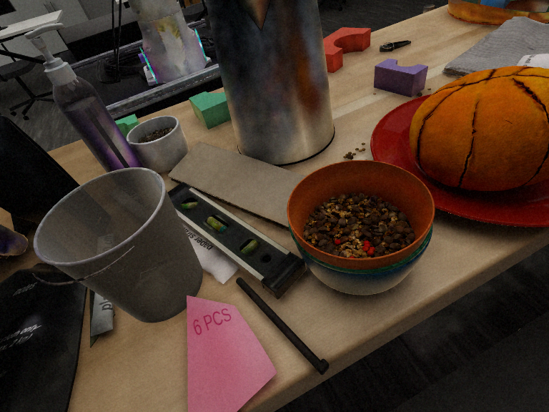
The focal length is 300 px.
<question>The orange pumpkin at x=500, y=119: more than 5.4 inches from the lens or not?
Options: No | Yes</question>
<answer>Yes</answer>
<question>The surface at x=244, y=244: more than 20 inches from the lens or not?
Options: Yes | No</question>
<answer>No</answer>
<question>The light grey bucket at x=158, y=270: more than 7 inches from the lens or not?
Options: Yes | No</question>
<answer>Yes</answer>
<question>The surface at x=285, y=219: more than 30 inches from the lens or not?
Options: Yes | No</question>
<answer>No</answer>
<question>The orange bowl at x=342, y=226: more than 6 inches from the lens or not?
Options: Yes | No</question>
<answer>Yes</answer>
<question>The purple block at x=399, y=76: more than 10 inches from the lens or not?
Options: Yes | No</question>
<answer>Yes</answer>
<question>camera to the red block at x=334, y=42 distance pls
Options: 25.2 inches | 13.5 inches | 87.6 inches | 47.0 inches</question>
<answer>25.2 inches</answer>
